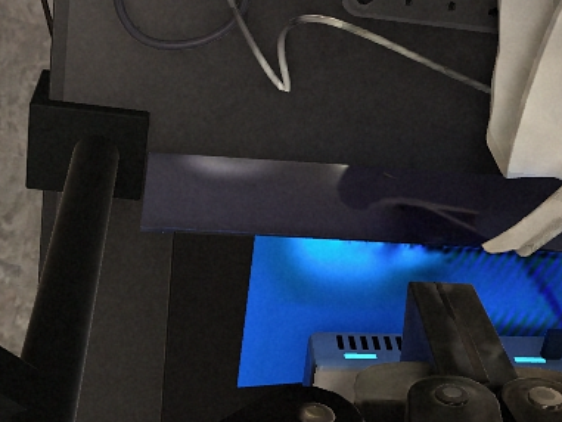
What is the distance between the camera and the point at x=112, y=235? roughly 61.8 centimeters
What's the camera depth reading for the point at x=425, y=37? roughly 56.1 centimeters
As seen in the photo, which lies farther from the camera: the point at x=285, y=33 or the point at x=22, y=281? the point at x=22, y=281
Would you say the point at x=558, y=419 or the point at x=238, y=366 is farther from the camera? the point at x=238, y=366
